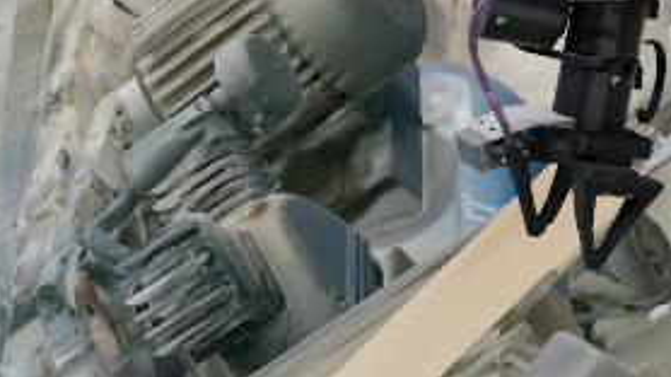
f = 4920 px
Measured from the camera, pixel (x=375, y=95) is 5.39 m away.
The estimated depth of pixel (x=483, y=361) from the camera is 4.04 m.
Straight-line distance, pixel (x=242, y=165) to pixel (x=418, y=76): 0.50 m.
The range from the camera to pixel (x=418, y=76) is 5.49 m.
The camera sees pixel (x=288, y=346) at a depth of 5.00 m.
Pixel (x=476, y=187) lies at roughly 5.35 m from the camera.
Relative to the camera, pixel (x=172, y=320) sits at a depth of 4.87 m.
